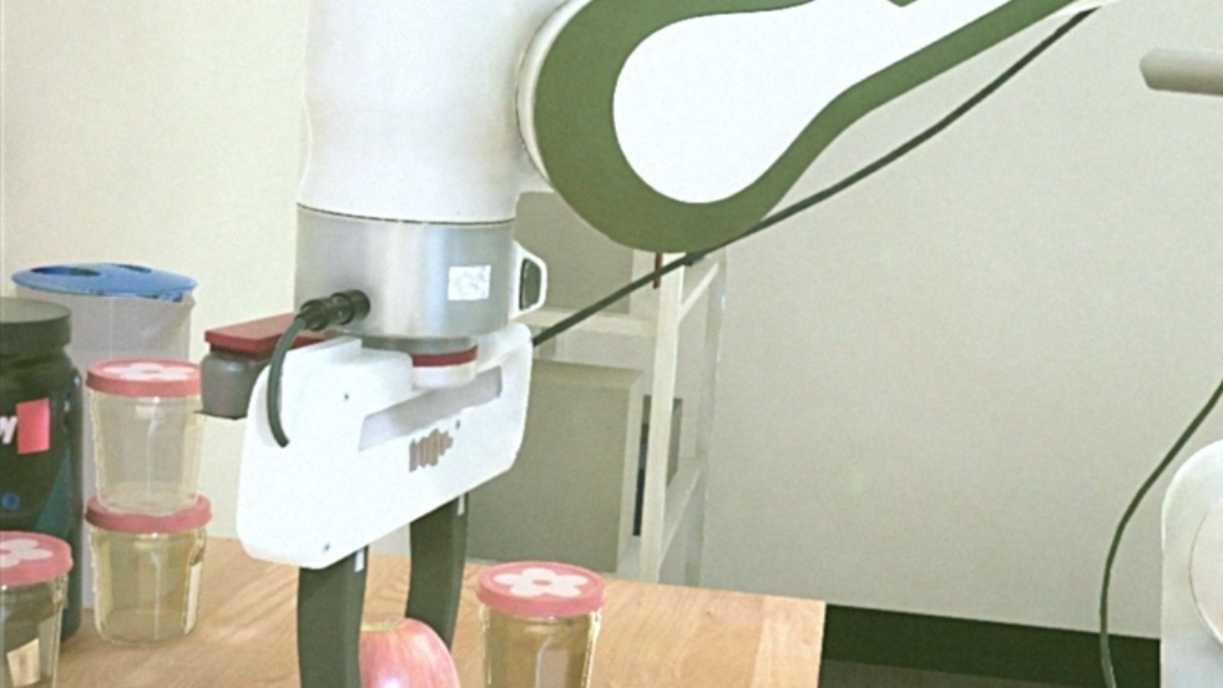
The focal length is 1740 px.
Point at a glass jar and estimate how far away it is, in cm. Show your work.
Location: (556, 679)
Endpoints: (481, 668), (588, 673)
Size in the image = √((588 - 481)² + (673 - 668)²) = 107 px
Actual size ≈ 7.0 cm
Depth = focal length · actual size / size in the image = 1740 · 7.0 / 107 = 113.8 cm
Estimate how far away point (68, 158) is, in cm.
142.5
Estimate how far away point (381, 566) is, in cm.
145.3
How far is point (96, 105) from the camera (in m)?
1.467
